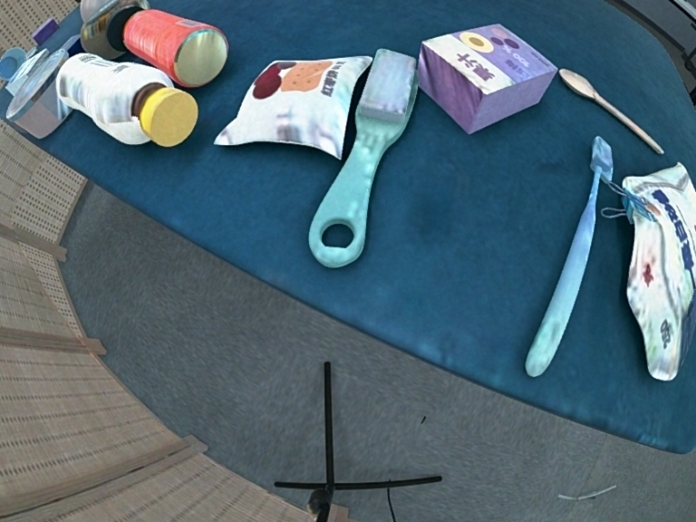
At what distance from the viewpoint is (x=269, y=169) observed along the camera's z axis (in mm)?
187

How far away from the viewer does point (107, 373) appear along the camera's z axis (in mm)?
770

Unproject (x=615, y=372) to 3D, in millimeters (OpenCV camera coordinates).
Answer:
(174, 73, 139)

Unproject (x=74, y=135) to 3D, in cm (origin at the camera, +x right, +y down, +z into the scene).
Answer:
(-29.1, -13.4, 22.0)

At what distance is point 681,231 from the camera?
0.421 feet

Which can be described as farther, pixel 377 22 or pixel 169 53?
pixel 377 22

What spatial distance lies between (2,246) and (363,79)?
1322 mm

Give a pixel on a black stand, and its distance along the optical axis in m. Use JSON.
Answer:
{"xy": [325, 492], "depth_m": 0.539}

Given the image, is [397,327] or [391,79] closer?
[397,327]

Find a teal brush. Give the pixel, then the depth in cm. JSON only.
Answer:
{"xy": [384, 120], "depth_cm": 18.2}

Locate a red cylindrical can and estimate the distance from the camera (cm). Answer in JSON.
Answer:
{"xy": [152, 35], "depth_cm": 18.0}

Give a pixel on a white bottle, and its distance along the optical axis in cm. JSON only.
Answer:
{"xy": [84, 83], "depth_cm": 16.3}

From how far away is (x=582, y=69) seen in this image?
0.712ft

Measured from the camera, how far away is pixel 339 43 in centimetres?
22.4

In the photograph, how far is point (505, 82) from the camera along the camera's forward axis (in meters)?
0.155

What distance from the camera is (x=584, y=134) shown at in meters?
0.190

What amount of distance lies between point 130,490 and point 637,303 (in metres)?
0.828

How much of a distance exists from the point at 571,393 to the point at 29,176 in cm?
156.6

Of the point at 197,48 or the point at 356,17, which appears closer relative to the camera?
the point at 197,48

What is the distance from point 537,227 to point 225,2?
41.7cm

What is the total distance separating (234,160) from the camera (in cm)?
19.1

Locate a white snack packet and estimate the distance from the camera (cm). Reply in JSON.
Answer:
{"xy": [298, 109], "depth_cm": 16.9}
